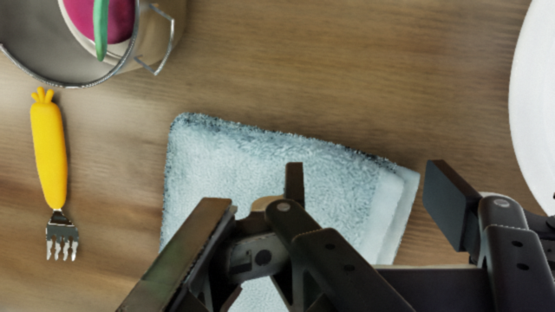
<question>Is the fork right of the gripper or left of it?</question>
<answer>Easy: left.</answer>
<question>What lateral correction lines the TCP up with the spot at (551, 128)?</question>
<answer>Around 4 inches right.</answer>
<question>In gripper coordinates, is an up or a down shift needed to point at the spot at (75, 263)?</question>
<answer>You'd move down.</answer>
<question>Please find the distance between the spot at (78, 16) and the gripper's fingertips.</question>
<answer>6 inches away.</answer>
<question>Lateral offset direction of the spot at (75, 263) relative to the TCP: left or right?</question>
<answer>Easy: left.</answer>
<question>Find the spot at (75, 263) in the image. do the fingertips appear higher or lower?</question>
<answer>The fingertips are higher in the image.</answer>
